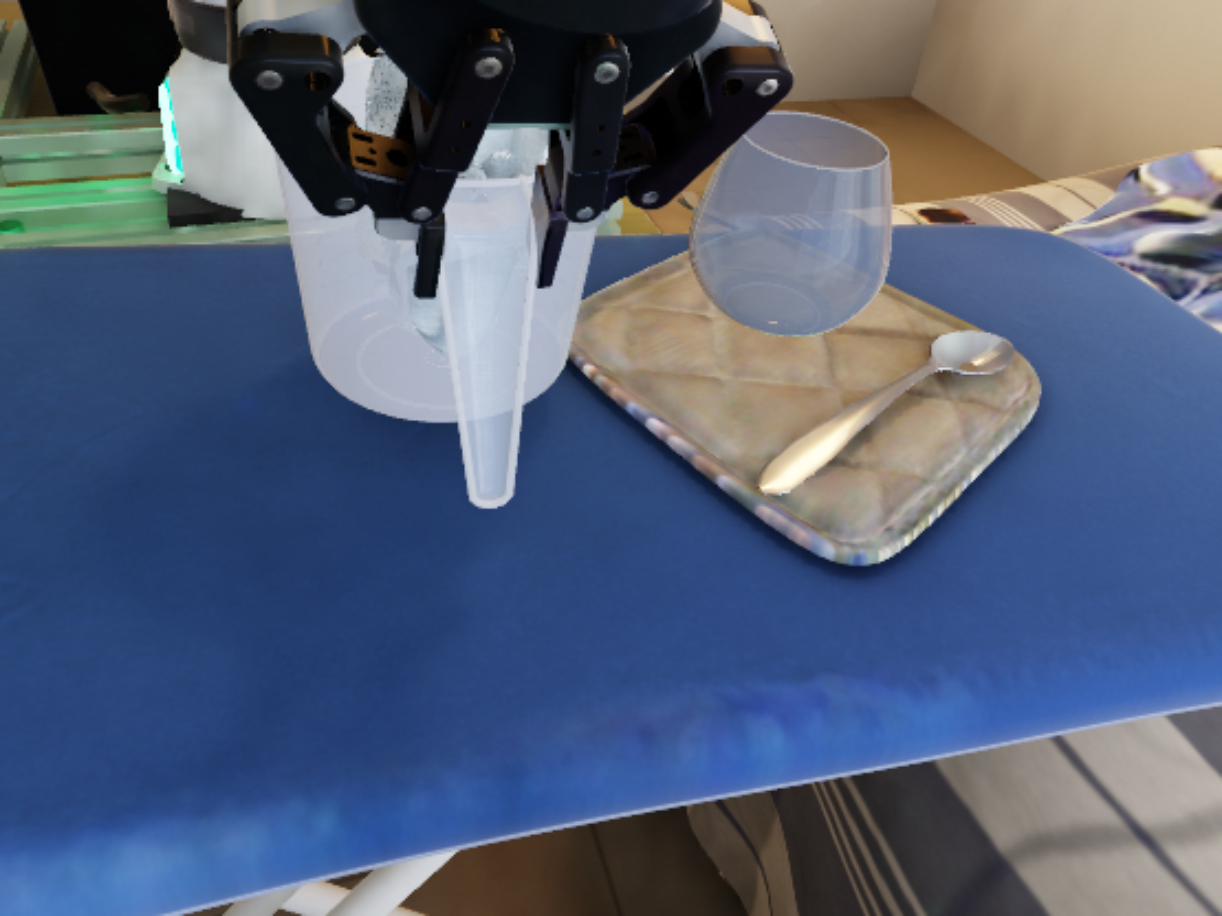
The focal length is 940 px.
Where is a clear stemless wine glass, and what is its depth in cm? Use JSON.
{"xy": [758, 232], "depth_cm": 42.9}
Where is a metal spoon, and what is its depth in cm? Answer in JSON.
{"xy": [784, 465], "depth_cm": 38.8}
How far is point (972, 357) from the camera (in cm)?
47.8
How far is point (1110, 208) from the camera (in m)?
1.074
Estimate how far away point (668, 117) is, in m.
0.273
